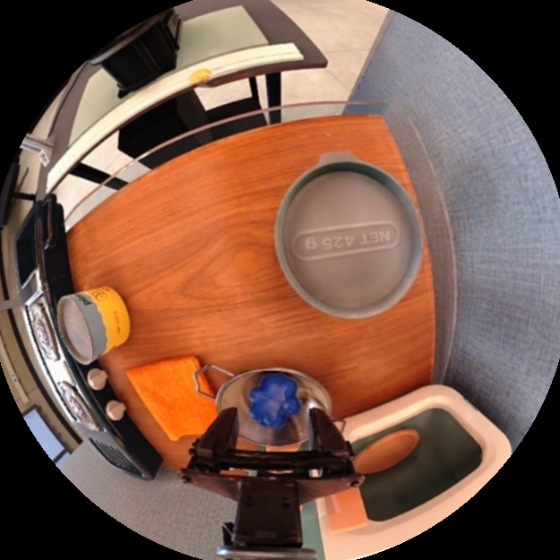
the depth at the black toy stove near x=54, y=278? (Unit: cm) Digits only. 12.5
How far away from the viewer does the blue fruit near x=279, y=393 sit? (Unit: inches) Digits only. 5.5
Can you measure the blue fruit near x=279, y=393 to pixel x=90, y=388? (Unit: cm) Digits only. 22.8
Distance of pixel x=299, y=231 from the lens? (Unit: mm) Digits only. 78
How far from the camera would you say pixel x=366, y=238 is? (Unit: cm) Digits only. 7.9
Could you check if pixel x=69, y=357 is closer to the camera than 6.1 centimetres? nope
